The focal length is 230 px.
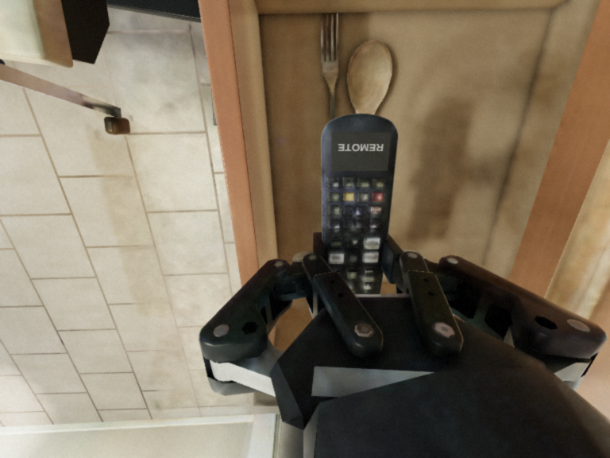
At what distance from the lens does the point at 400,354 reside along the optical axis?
7.2 centimetres

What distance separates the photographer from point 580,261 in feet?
0.357

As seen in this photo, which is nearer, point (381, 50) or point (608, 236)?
point (608, 236)

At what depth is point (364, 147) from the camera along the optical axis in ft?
0.431

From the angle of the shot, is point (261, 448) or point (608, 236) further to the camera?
point (261, 448)

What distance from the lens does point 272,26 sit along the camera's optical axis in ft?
0.867

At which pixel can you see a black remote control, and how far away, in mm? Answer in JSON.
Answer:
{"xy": [359, 138], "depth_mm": 130}

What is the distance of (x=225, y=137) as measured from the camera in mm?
162

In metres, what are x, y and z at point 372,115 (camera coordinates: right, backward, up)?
(0.037, -0.127, 0.063)

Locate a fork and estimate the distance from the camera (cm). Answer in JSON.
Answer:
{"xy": [332, 77], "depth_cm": 27.9}

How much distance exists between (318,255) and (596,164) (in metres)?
0.188

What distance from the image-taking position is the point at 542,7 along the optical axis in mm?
265

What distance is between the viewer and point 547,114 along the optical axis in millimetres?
279

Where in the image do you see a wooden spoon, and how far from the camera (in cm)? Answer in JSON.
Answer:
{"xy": [372, 73], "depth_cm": 27.7}

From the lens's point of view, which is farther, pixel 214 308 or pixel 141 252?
pixel 214 308

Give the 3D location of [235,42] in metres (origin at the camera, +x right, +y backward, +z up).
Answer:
(-0.046, -0.150, 0.122)

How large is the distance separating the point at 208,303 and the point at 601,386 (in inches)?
49.05

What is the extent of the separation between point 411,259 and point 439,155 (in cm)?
26.8

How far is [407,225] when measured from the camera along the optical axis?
1.173ft

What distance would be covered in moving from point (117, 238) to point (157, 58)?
0.745 m
